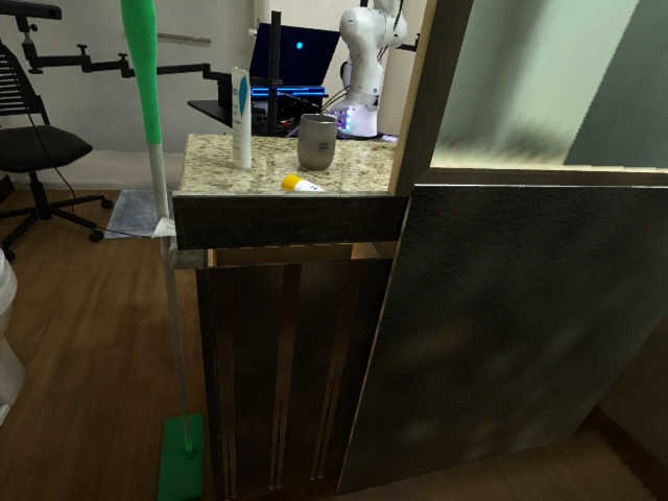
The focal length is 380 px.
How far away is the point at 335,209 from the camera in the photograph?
562 millimetres

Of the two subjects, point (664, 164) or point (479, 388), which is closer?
point (664, 164)

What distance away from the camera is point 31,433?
3.593 feet

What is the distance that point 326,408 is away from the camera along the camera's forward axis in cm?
83.8

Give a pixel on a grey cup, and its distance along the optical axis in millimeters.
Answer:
(311, 158), 824 millimeters

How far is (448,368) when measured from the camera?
33.90 inches

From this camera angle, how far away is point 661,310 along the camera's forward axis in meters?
0.988

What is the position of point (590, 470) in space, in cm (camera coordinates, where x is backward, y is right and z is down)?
(-121.3, 82.4, 70.7)

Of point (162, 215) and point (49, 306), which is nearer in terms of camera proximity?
point (162, 215)

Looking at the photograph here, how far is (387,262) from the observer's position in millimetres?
648

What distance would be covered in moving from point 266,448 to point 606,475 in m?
1.118

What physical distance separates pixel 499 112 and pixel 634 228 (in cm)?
45.3

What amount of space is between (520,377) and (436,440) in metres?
0.287

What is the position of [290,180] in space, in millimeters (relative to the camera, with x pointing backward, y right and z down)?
(-712, -82, -133)

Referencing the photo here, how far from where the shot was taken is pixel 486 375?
3.028ft

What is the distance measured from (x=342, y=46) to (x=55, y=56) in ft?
5.836

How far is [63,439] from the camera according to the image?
1.091 meters

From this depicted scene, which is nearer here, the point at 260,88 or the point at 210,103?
the point at 260,88
